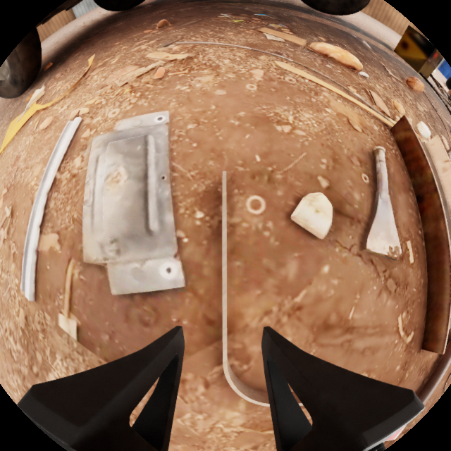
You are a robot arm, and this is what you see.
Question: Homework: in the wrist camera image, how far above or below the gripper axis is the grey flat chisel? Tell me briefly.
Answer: Just 3.8cm up.

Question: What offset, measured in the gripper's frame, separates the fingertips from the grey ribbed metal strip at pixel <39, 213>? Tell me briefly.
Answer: You'd move 21.8cm to the left, 5.9cm up and 7.2cm forward.

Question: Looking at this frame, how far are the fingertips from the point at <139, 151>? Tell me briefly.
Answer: The gap is 15.5cm.

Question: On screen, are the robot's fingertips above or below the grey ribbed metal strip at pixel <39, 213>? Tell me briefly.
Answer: In the picture, the robot's fingertips are below the grey ribbed metal strip at pixel <39, 213>.

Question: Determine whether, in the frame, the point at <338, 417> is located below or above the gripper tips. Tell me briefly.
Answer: In the frame, the point at <338, 417> is below the gripper tips.

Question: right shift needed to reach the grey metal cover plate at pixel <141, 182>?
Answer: No.

